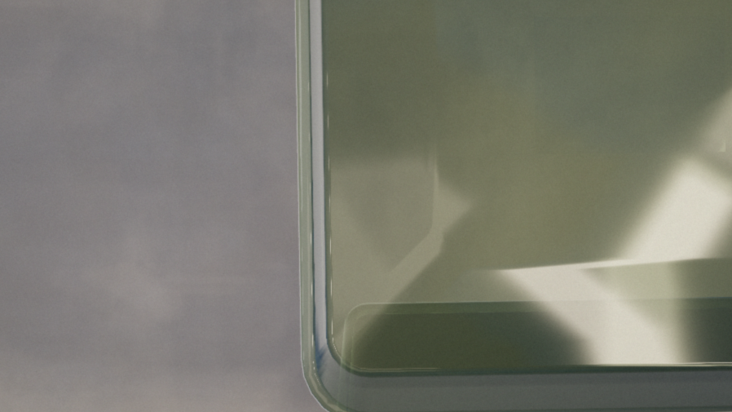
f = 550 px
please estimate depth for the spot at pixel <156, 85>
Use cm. 9.8 centimeters
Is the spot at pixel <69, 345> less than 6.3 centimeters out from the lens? No
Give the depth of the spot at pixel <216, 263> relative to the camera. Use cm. 11.0 centimeters
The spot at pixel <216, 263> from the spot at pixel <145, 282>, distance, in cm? 1.5 centimeters
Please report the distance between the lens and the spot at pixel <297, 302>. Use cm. 11.3 centimeters
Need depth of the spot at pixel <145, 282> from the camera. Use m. 0.111 meters
